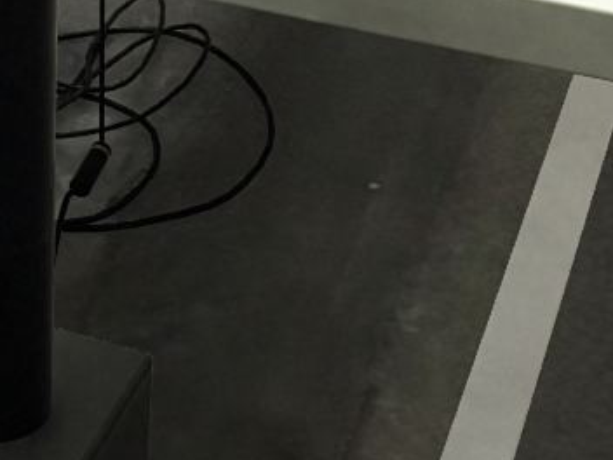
measured depth of the point at [239, 358]: 5.2 ft
measured depth of the point at [444, 265]: 5.7 ft
distant one of the point at [241, 415], the point at [314, 182]: The point at [314, 182]
the point at [258, 117] behind the point at [404, 358] (depth): 0.9 ft
distance from camera to the point at [46, 272]: 1.3 ft
real distance the point at [46, 272] to the point at [241, 415]: 3.8 ft
